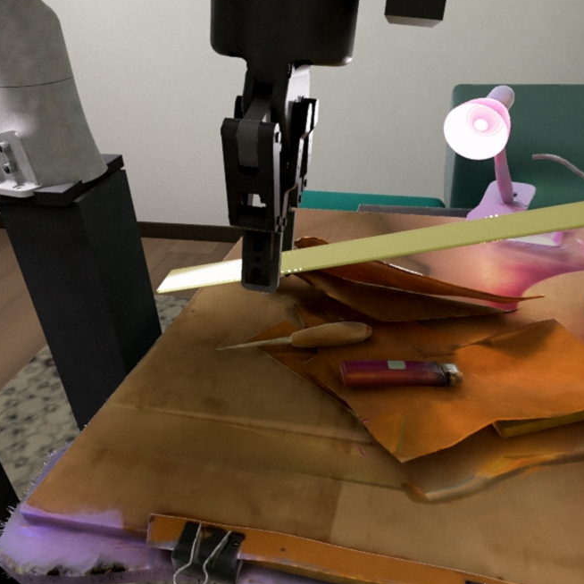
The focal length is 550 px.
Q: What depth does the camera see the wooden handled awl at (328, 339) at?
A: The camera sees the wooden handled awl at (328, 339) at a depth of 0.421 metres.
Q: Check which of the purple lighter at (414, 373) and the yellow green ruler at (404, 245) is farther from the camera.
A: For the purple lighter at (414, 373) versus the yellow green ruler at (404, 245), the deeper object is the purple lighter.
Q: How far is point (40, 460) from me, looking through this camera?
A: Point (40, 460) has a depth from the camera of 1.401 metres.
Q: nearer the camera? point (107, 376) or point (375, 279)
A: Between point (107, 376) and point (375, 279), the lens is nearest to point (375, 279).
